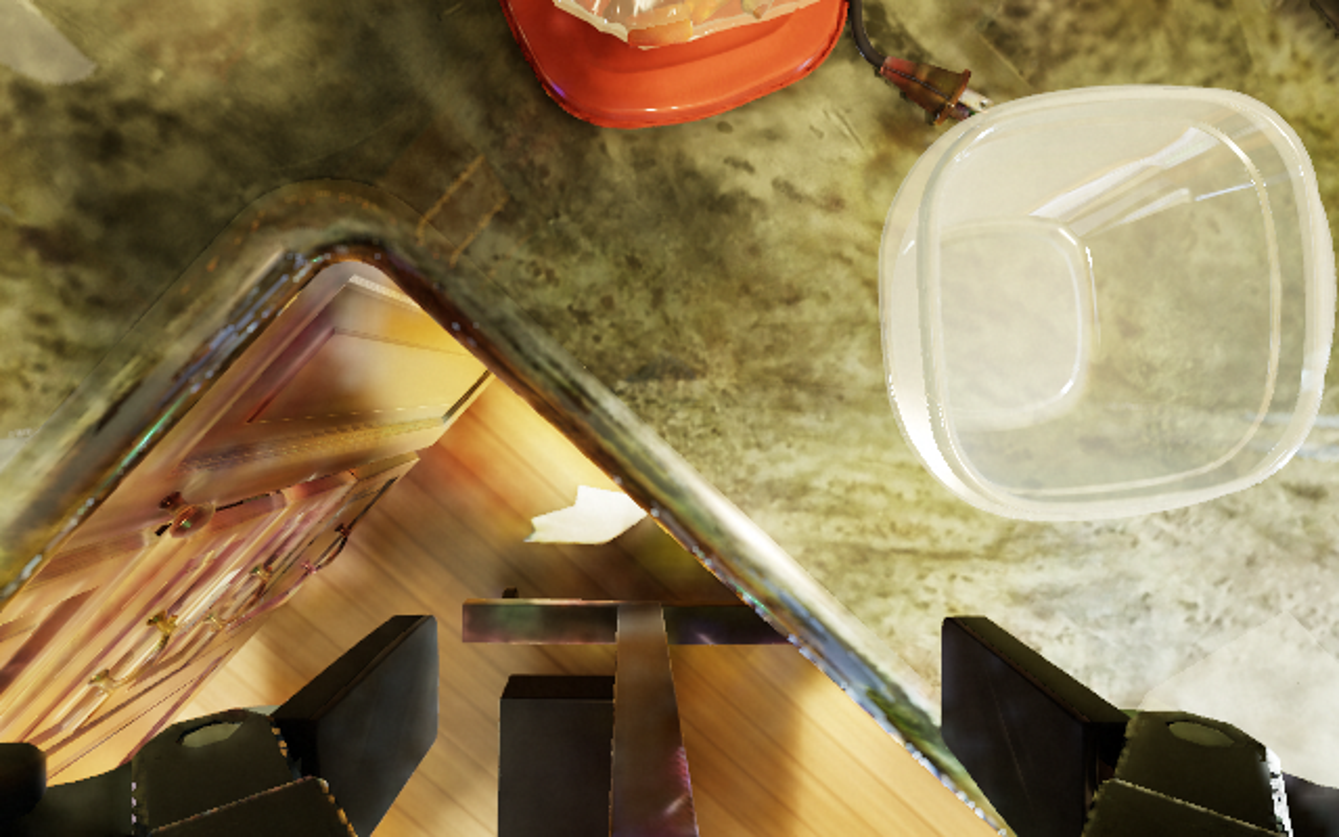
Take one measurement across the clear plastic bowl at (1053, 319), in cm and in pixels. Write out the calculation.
Actual size ≈ 15.4 cm
Edges: (1107, 86), (1107, 518)
Size in pixels = 518 − 86 = 432 px
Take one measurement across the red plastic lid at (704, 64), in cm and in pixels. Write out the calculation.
Actual size ≈ 13.6 cm
Edges: (529, 64), (819, 64)
Size in pixels = 819 − 529 = 290 px
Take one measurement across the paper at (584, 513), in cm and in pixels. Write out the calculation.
Actual size ≈ 11.2 cm
Edges: (583, 543), (585, 485)
Size in pixels = √((585 − 583)² + (543 − 485)²) = 58 px
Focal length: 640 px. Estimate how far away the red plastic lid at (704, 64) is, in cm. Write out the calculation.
Distance = focal length × actual size / size in pixels = 640 × 13.6 / 290 = 30.0 cm
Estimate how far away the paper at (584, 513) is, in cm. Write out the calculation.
Distance = focal length × actual size / size in pixels = 640 × 11.2 / 58 = 123.6 cm
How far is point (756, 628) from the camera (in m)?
1.14
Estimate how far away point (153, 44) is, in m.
0.29
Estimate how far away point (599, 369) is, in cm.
31.1
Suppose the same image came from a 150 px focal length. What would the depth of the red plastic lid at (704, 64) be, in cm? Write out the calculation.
Distance = focal length × actual size / size in pixels = 150 × 13.6 / 290 = 7.0 cm
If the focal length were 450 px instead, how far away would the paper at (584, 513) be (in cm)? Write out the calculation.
Distance = focal length × actual size / size in pixels = 450 × 11.2 / 58 = 86.9 cm
